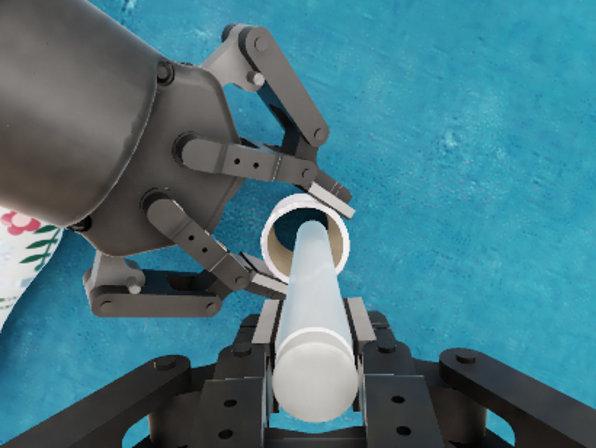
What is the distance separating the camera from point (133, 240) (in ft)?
0.581

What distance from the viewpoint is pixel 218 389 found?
3.35 inches

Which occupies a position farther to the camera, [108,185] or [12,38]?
[108,185]

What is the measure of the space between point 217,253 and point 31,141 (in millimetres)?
88

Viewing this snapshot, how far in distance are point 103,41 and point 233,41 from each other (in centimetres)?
5.5

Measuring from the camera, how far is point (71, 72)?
0.125 metres

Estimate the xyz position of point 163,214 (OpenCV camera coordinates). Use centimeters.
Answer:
(-5.3, -0.3, 17.0)

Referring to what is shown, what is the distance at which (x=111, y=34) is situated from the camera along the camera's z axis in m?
0.139

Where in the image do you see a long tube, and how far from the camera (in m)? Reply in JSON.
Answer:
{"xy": [314, 304], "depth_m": 0.127}

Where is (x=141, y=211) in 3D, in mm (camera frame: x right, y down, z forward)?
(-62, -4, 173)

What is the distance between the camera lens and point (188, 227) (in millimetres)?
181

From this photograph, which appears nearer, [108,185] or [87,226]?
[108,185]

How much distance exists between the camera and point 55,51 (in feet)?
0.402

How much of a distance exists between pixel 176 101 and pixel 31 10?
2.09 inches

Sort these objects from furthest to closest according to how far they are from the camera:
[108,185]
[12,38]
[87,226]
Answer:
1. [87,226]
2. [108,185]
3. [12,38]

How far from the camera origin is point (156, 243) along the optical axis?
18.3cm

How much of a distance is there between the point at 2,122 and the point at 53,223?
43 mm

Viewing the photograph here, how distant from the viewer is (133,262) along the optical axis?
19.5 cm
